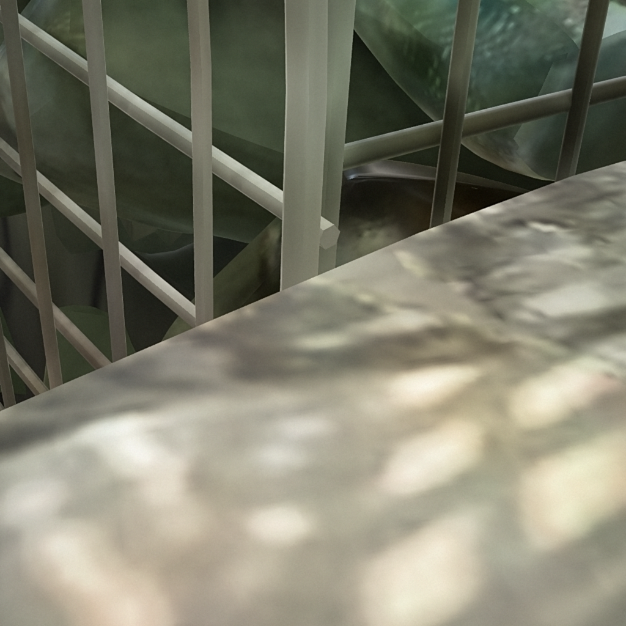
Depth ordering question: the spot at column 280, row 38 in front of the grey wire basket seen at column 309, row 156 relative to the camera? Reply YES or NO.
NO
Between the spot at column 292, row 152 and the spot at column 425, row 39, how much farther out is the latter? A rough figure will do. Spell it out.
ten centimetres
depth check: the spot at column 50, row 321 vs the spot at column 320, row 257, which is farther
the spot at column 50, row 321
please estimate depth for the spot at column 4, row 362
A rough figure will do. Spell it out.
thirty-nine centimetres
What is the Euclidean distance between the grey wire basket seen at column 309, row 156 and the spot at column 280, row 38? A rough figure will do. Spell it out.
fifteen centimetres
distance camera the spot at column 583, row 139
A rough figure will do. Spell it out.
twenty-nine centimetres
